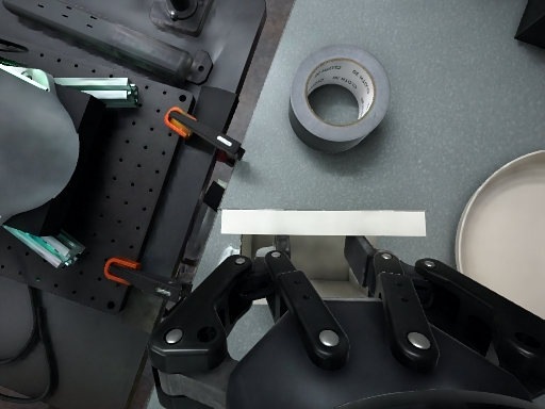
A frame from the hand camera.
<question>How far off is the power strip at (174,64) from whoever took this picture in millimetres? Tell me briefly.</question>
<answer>Estimated at 308 mm.</answer>
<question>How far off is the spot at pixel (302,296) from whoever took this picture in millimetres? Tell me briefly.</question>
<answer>Estimated at 87 mm.</answer>
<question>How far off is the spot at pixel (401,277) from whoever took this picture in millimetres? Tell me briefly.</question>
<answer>Estimated at 99 mm.</answer>
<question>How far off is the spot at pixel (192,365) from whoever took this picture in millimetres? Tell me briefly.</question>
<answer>Estimated at 72 mm.</answer>
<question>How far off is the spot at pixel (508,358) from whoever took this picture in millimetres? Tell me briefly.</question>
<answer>Estimated at 75 mm.</answer>
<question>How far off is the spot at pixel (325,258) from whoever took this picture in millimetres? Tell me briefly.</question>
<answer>Estimated at 318 mm.</answer>
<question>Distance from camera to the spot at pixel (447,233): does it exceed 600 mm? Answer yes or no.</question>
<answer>no</answer>
